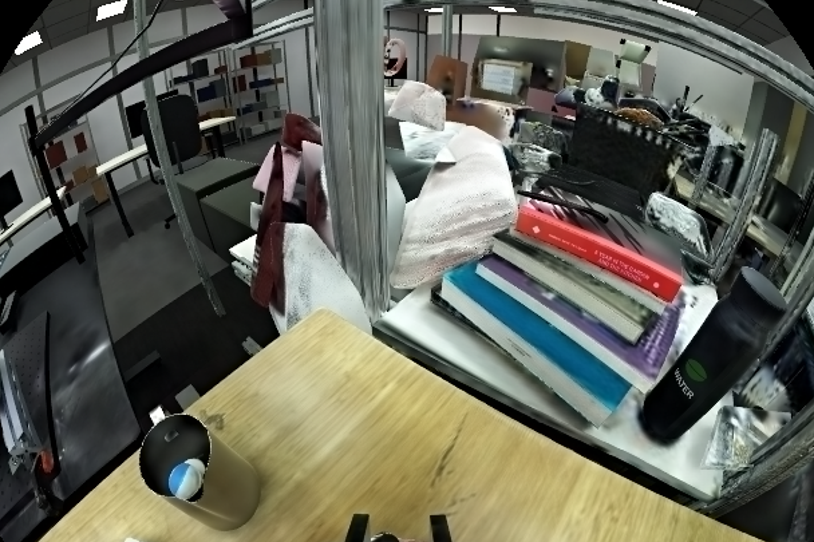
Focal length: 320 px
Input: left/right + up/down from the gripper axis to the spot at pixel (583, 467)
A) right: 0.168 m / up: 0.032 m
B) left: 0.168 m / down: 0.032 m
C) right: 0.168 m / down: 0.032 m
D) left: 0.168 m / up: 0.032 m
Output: C)
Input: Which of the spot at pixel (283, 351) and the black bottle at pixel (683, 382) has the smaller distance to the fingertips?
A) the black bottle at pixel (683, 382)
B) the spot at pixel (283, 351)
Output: B)
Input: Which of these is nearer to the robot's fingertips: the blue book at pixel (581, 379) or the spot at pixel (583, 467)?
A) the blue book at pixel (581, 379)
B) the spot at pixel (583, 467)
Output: B)
